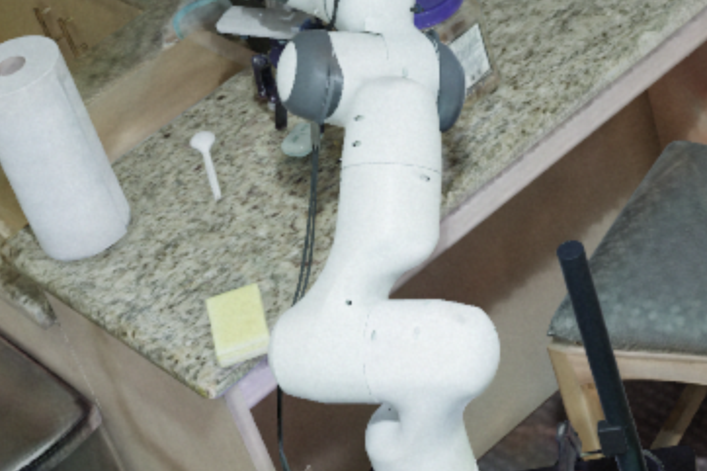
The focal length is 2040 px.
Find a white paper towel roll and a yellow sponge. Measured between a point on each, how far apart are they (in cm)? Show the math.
White paper towel roll: pixel (71, 215), depth ≈ 270.8 cm
Yellow sponge: pixel (237, 317), depth ≈ 253.9 cm
Difference in the image plane ≈ 26.7 cm
Depth difference = 270.8 − 253.9 = 16.9 cm
Distance = √(difference in the image plane² + depth difference²) = √(26.7² + 16.9²) = 31.6 cm
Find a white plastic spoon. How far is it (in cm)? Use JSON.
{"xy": [204, 147], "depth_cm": 287.1}
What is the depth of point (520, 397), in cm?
366.3
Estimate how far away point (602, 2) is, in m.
2.922
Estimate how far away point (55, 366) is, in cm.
307.0
